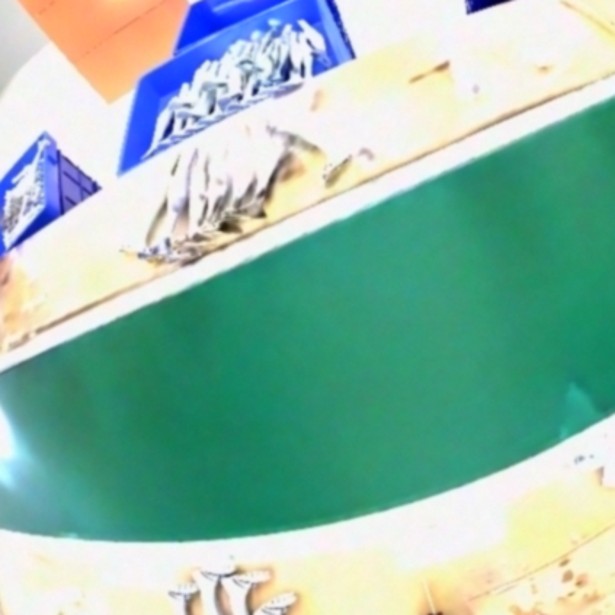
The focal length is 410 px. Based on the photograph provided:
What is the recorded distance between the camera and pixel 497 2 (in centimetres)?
95.1

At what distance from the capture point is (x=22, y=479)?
2.205 ft

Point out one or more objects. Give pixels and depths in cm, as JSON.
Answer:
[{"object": "green conveyor belt", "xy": [393, 298], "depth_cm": 50.2}, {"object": "stained sheet", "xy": [611, 569], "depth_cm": 29.6}]

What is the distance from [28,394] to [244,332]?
0.56m

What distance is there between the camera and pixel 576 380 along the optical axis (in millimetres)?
384

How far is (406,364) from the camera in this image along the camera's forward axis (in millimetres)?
472

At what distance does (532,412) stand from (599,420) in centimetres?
8.0

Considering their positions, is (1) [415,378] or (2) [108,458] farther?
(2) [108,458]

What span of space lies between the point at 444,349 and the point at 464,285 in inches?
3.27

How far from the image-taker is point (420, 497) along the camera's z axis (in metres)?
0.42

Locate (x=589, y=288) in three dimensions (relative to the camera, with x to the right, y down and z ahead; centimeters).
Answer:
(33.0, -0.6, 40.3)

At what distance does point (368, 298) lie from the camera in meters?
0.52

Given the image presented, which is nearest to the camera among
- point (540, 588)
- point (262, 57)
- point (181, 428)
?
point (540, 588)

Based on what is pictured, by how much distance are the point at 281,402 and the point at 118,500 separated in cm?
34.0

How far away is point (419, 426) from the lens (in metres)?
0.44

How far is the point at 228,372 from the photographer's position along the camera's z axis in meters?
0.56

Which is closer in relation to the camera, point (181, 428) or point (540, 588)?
point (540, 588)

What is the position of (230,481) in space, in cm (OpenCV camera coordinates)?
(-10.6, 23.5, 51.2)
